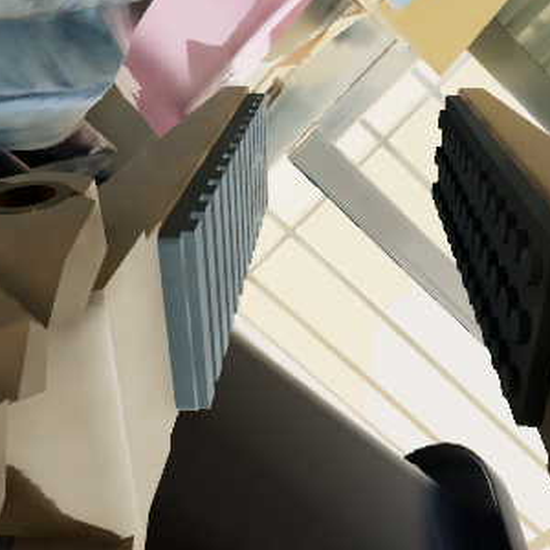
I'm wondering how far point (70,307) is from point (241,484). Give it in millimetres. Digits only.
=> 183
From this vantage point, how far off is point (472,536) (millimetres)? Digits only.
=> 287
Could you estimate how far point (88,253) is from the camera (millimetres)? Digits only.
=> 37
